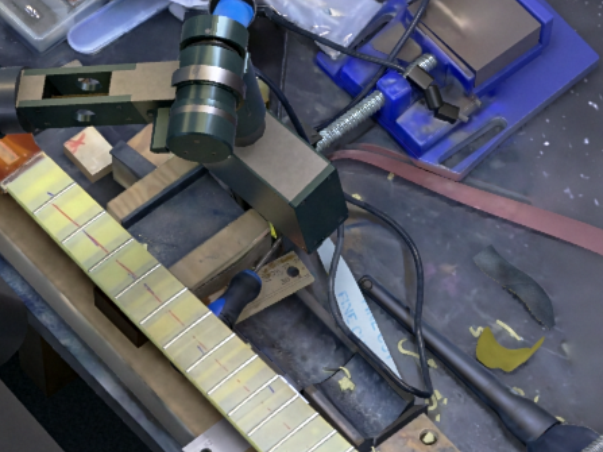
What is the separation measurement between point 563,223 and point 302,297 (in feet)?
0.74

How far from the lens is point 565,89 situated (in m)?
2.25

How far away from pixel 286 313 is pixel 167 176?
14.2 centimetres

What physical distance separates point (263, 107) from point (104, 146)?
0.24 m

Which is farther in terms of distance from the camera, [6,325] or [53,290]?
[53,290]

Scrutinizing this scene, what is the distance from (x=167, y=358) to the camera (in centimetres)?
207.3

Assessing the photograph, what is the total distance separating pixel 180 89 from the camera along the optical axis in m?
1.89

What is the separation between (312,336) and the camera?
6.882 feet

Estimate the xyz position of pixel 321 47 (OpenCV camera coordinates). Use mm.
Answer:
(16, -144, 2250)

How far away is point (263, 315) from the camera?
2.11 metres

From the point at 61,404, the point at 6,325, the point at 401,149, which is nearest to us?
the point at 6,325

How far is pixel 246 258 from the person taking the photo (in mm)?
2114

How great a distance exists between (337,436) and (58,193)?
0.948 feet

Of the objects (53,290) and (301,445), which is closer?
(301,445)

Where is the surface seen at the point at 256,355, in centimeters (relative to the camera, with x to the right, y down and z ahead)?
(-3.2, 9.3, 201.5)

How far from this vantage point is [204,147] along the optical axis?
1878 mm

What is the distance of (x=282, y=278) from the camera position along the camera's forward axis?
211.2cm
